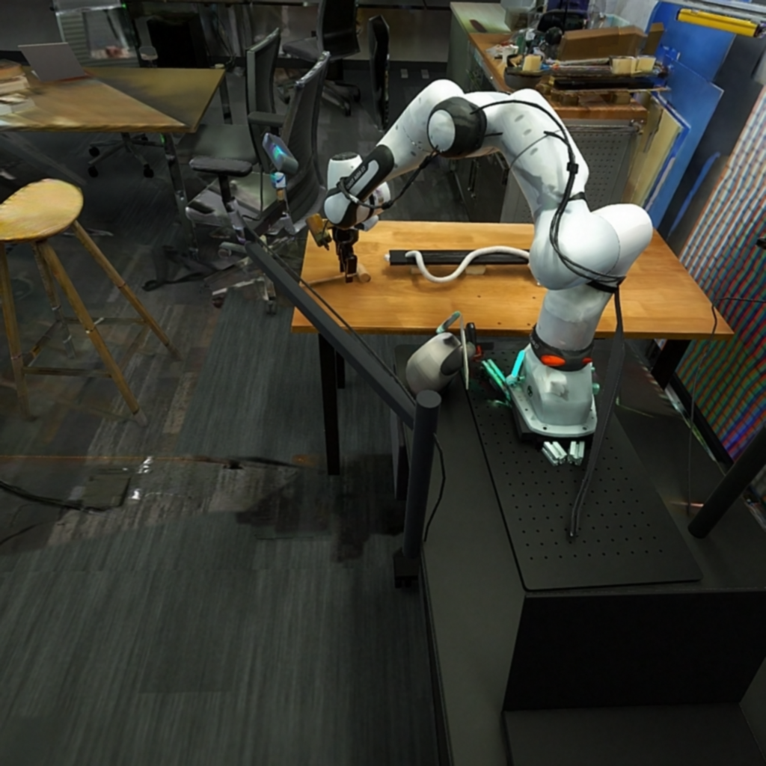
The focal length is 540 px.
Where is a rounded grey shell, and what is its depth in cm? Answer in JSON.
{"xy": [437, 377], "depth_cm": 111.1}
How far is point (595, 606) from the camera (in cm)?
65.4
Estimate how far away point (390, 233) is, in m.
1.823
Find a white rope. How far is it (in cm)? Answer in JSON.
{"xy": [471, 255], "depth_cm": 159.2}
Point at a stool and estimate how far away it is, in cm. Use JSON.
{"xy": [27, 209], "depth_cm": 179.0}
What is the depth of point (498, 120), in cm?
95.5
